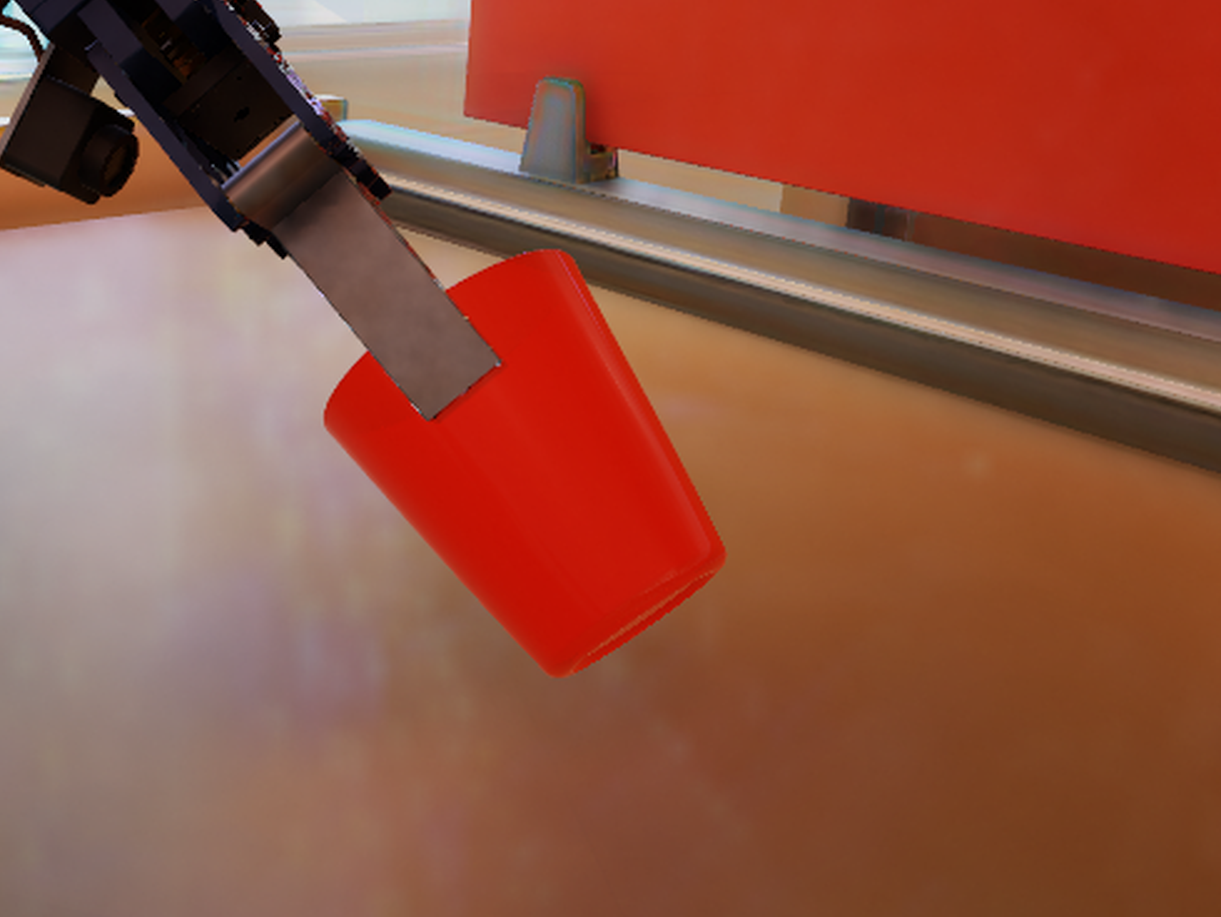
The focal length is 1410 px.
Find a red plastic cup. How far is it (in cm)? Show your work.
Location: (611, 494)
Edges: (432, 548), (640, 386)
Size in pixels = √((640 − 432)² + (548 − 386)²) = 264 px
Physical size ≈ 6.4 cm
Distance from the camera = focal length × physical size / size in pixels = 1410 × 6.4 / 264 = 34.2 cm
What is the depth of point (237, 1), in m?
0.33
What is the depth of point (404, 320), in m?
0.32
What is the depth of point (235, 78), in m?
0.32
